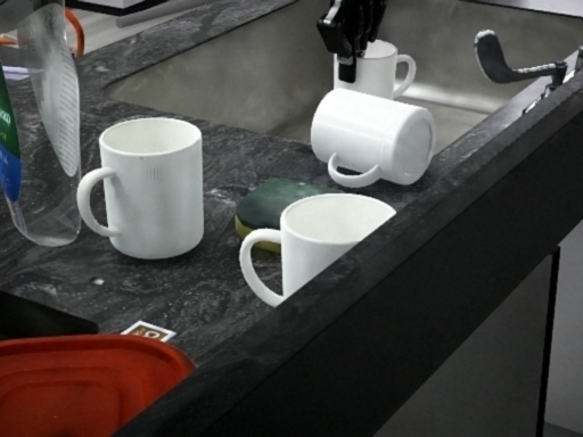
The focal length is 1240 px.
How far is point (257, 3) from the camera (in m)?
1.599
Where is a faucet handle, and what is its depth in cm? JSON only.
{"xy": [485, 58], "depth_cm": 111.9}
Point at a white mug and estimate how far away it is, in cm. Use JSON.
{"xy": [136, 180], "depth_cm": 91.9}
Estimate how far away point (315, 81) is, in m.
1.692
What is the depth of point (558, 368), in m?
2.002
